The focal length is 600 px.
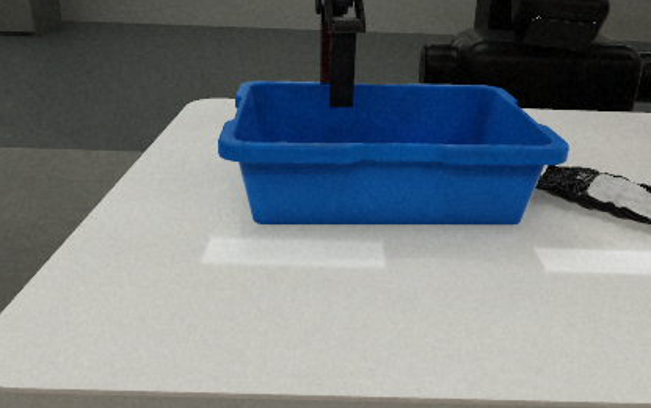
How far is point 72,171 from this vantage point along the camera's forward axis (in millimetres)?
2104

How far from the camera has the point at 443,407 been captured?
1.208 feet

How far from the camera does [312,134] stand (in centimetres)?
71.5

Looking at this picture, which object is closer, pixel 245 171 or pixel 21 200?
pixel 245 171

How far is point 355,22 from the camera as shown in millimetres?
519

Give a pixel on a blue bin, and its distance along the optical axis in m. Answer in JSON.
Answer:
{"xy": [367, 145], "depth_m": 0.513}

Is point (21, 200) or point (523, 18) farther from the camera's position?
point (21, 200)

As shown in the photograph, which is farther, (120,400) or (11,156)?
(11,156)

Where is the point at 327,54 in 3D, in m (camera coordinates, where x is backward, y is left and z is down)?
(-0.645, -0.002, -0.164)

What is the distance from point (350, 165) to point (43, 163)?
6.343 feet

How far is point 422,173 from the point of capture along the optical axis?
535 millimetres

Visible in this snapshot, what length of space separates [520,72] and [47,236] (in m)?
1.33

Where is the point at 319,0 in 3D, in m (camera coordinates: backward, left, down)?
(-0.611, 0.006, -0.212)

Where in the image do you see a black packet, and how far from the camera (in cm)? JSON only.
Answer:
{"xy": [565, 179], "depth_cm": 61.9}

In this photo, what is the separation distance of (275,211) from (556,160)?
0.839ft

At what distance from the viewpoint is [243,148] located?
0.50 meters

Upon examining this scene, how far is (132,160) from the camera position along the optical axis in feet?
7.25

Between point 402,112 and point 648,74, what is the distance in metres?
0.63

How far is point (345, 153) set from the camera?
507 mm
